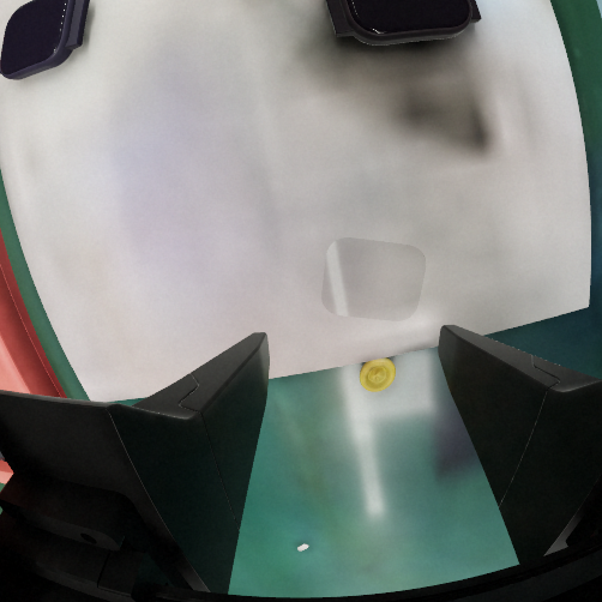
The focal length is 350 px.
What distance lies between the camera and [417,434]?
188mm

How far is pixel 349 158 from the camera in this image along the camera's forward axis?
5.29 inches

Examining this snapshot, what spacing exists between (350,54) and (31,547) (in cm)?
17.0

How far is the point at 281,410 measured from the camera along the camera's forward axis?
7.38 inches

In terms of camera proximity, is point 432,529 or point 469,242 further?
point 432,529

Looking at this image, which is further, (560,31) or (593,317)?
(593,317)

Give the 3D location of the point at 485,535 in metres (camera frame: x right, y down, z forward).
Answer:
(0.156, 0.205, 0.231)

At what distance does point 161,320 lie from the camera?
168 mm

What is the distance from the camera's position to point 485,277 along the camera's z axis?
0.15m

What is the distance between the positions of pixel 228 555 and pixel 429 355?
13.7 centimetres

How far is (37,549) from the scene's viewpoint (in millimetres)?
32

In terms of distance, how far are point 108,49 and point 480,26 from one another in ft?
0.55

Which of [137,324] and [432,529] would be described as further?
[432,529]

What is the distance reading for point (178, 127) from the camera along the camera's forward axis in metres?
0.13

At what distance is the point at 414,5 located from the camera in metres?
0.10

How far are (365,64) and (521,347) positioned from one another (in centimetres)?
15.9

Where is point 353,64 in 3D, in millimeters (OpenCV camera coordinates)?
(19, -95, 120)
